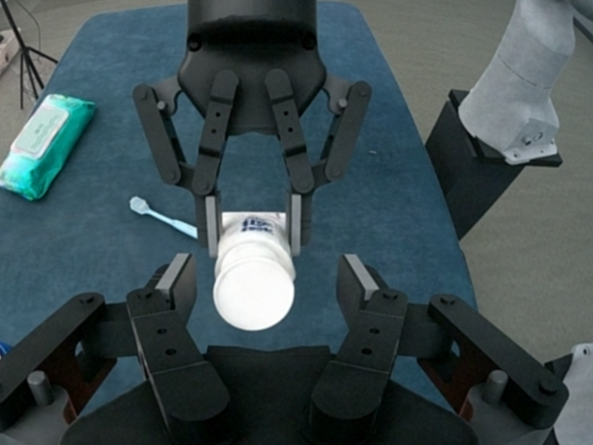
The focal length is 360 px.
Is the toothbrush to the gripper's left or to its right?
left
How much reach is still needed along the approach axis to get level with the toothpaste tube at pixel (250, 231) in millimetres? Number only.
13
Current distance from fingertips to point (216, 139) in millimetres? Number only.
77
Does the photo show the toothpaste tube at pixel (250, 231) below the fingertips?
no
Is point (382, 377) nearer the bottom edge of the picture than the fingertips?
yes
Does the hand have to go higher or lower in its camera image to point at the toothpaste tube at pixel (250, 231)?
up
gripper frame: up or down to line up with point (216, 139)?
up
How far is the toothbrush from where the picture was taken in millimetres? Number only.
433
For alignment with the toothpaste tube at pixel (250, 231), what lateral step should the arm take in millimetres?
7 to the left
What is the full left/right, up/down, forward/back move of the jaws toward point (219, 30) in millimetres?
23 to the left; 112 up; 37 forward
